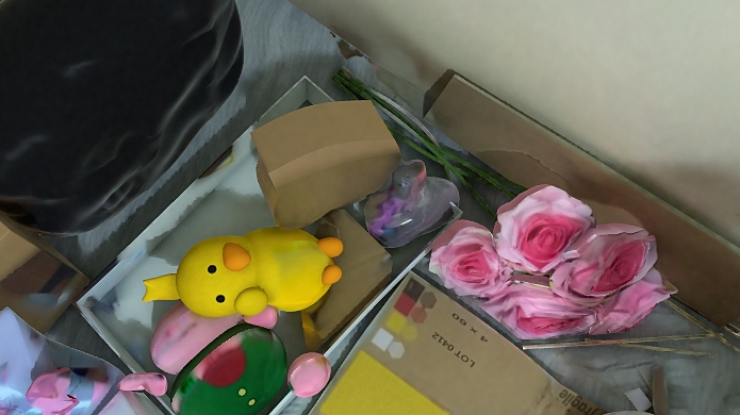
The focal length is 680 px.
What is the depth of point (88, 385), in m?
0.558
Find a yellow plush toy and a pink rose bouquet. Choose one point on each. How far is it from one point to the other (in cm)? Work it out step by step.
Yellow plush toy: at (257, 271), depth: about 56.7 cm
Pink rose bouquet: at (543, 247), depth: about 56.2 cm
Difference in the image plane: about 23.7 cm
Depth difference = 56.7 - 56.2 = 0.5 cm
Straight-line distance = sqrt(difference in the image plane^2 + depth difference^2) = sqrt(23.7^2 + 0.5^2) = 23.7 cm
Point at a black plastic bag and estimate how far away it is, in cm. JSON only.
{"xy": [44, 137], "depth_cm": 50.4}
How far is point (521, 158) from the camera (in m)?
0.624
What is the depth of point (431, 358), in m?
0.619
